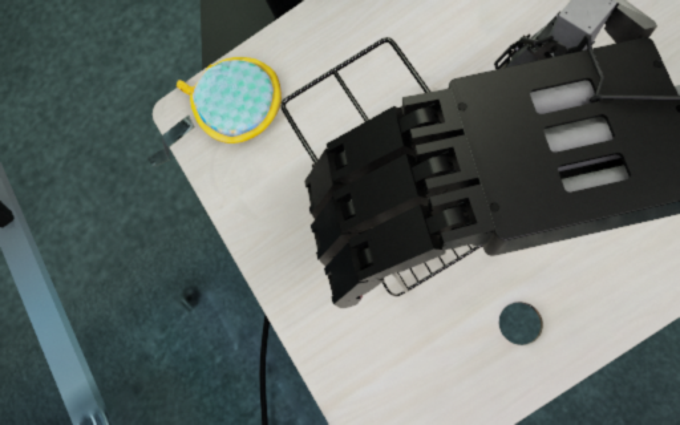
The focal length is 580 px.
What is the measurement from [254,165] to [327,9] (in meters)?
0.239

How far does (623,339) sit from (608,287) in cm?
5.8

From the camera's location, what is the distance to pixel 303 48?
2.603 feet

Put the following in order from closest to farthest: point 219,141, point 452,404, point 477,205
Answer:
point 477,205
point 452,404
point 219,141

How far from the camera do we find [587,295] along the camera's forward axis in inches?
26.01

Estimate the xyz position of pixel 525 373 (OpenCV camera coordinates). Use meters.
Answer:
(0.209, 0.182, 0.655)

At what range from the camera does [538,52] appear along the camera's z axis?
39.2 cm

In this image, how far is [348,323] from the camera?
2.304 feet

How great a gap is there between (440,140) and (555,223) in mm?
84

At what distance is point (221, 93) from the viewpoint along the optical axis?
0.769m

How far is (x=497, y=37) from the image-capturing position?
746 mm

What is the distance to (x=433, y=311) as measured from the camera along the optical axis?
68.7cm

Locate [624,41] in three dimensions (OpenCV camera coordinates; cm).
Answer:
(17.7, -10.6, 36.1)

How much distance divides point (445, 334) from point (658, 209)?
1.240 ft

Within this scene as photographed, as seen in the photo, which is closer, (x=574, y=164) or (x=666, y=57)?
(x=574, y=164)

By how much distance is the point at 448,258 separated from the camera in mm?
698

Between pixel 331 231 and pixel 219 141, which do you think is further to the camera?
pixel 219 141
